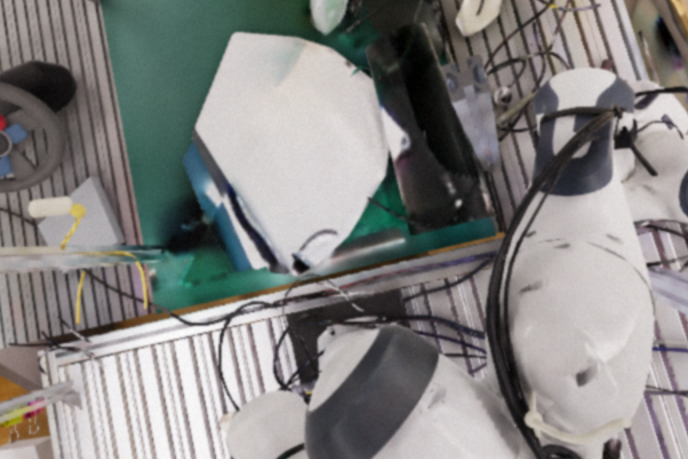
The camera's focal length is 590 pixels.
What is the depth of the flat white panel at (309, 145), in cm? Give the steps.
True size: about 42.9 cm
Endpoints: (233, 33), (359, 217)
Size in pixels = sqrt((359 - 233)^2 + (217 - 33)^2) = 223 px
Depth = focal length * true size / size in pixels = 590 * 42.9 / 223 = 113.5 cm
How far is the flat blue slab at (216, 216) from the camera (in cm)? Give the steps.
True size: about 26.1 cm
Endpoints: (187, 150), (242, 272)
Size in pixels = sqrt((242 - 187)^2 + (272 - 150)^2) = 134 px
Depth = focal length * true size / size in pixels = 590 * 26.1 / 134 = 114.9 cm
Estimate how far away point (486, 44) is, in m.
1.026
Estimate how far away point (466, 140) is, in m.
0.932
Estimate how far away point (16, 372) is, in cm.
170.0
